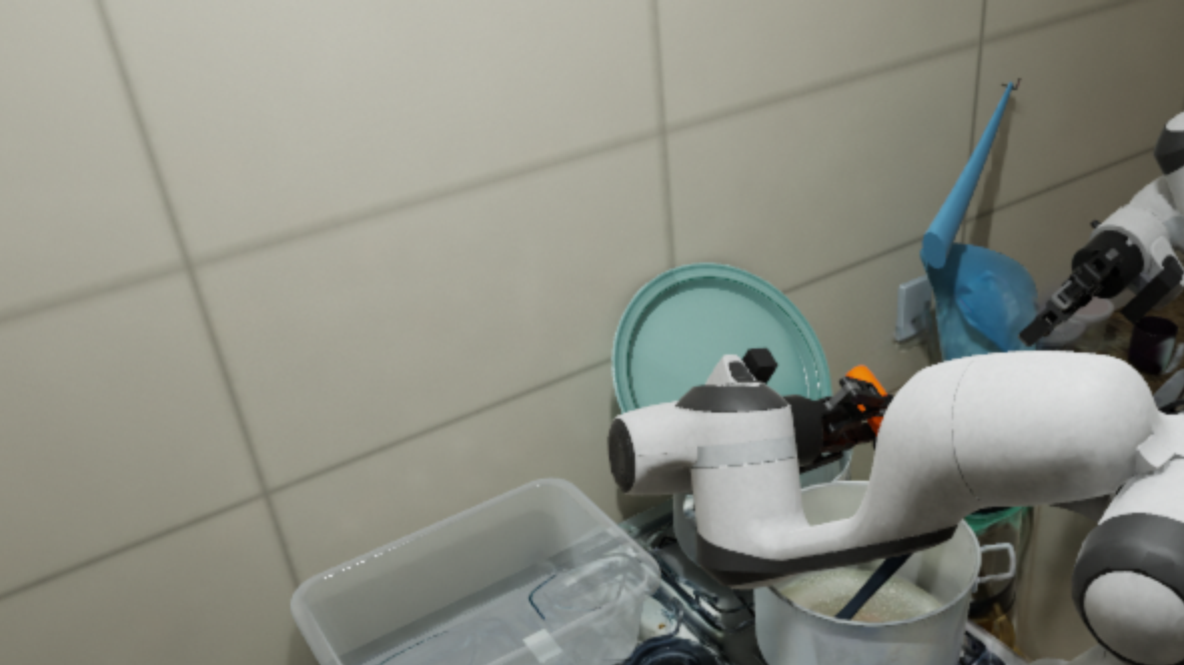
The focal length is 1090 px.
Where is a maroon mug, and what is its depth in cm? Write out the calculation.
Pixel: (1158, 337)
Opposite edges: (1146, 374), (1157, 316)
Size in pixels = sqrt((1157 - 1146)**2 + (374 - 316)**2) = 59 px
True size ~ 11.8 cm
Depth = focal length * true size / size in pixels = 1090 * 11.8 / 59 = 218.0 cm
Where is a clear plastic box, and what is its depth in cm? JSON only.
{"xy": [539, 537], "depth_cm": 153.6}
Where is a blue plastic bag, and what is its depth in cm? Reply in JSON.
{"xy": [980, 297], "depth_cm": 172.9}
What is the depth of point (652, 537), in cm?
161.7
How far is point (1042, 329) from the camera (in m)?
1.377
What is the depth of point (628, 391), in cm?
146.7
